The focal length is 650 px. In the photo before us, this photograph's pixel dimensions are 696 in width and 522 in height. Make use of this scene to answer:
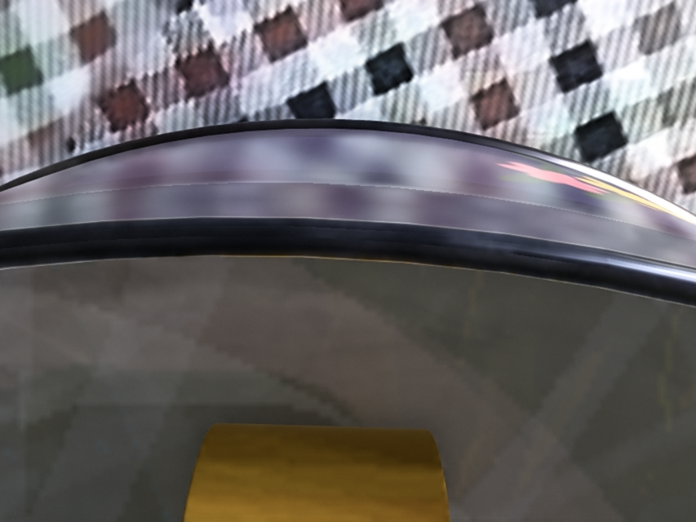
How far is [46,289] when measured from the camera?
111mm

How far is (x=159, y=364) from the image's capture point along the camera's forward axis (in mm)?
115

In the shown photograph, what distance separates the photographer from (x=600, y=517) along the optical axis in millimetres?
123

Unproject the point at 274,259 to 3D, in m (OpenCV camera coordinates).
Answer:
(-0.012, 0.000, 0.109)

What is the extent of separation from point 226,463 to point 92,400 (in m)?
0.05

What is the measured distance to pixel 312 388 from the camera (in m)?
0.12

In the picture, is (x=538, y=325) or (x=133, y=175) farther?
(x=538, y=325)

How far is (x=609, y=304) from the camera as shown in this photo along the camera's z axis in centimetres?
11.0

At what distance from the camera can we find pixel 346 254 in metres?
0.04

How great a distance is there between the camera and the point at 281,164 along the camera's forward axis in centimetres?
6.8

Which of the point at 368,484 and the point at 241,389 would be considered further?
the point at 241,389

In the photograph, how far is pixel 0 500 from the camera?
0.12m

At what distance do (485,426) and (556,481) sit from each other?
1.8 cm

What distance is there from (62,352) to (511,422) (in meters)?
0.08

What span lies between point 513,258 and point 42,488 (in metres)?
0.12

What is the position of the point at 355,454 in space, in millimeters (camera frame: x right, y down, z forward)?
(1, 26, 86)

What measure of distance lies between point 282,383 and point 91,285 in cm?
3.7

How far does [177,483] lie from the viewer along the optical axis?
0.12 m

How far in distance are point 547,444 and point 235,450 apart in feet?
0.20

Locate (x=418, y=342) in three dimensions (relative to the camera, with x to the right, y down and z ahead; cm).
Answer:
(1.2, 1.4, 11.3)
